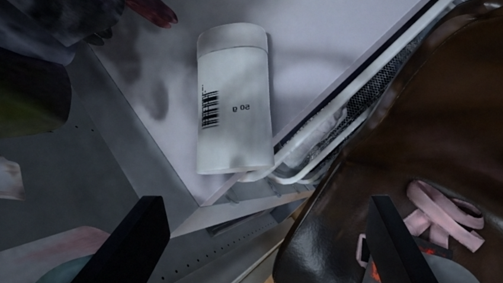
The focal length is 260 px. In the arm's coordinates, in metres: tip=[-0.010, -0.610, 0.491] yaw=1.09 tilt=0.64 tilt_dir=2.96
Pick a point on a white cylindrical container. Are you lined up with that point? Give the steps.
White cylindrical container: at (241, 83)
Spot straight below the gripper: (331, 187)
Gap right in the image ≈ -0.038 m
Gap up in the image ≈ 0.077 m
Image right, in the arm's axes = (cos(yaw), sin(yaw)) = (cos(1.09), sin(1.09)) = (0.462, 0.887)
Image up, in the arm's axes = (-sin(yaw), cos(yaw)) = (-0.887, 0.462)
Move = gap right × image right + gap up × image up = -0.038 × (0.462, 0.887) + 0.077 × (-0.887, 0.462) = (-0.086, 0.002) m
Target = tip + move = (-0.010, -0.610) + (-0.086, 0.002) = (-0.096, -0.608) m
Length of the move = √((-0.086)² + 0.002²) = 0.086 m
Lined up (within 0.02 m)? 0.086 ≥ 0.02, so no
